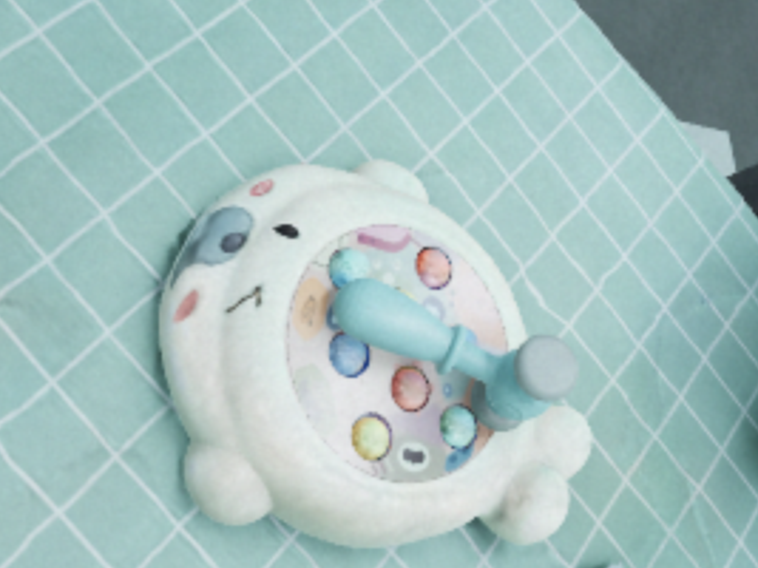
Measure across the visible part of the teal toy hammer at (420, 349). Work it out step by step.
Actual size ≈ 12.1 cm
Edge pixels: (338, 323), (567, 396)
Size in pixels = sqrt((567 - 338)^2 + (396 - 323)^2) = 240 px
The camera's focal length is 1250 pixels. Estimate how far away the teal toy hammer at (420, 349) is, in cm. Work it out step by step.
Distance from the camera = focal length * actual size / size in pixels = 1250 * 12.1 / 240 = 63.0 cm
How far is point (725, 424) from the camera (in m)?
0.859
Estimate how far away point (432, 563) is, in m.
0.691
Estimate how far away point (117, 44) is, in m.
0.678
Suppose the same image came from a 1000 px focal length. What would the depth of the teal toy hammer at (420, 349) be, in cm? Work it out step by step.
Distance from the camera = focal length * actual size / size in pixels = 1000 * 12.1 / 240 = 50.4 cm
